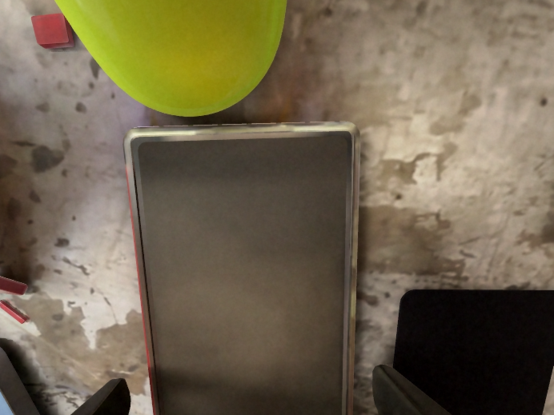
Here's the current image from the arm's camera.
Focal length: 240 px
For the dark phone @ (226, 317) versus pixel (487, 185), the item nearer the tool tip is the dark phone @ (226, 317).
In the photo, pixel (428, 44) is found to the right of the gripper.
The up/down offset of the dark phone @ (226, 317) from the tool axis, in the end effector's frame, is 20 millimeters up.
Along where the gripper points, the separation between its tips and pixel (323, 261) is 19 millimeters.
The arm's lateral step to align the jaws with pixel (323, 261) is 29 millimeters to the right.
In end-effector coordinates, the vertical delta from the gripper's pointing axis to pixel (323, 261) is 41 millimeters up.
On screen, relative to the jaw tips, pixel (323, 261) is higher.
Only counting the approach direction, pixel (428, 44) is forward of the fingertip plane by 47 millimeters.
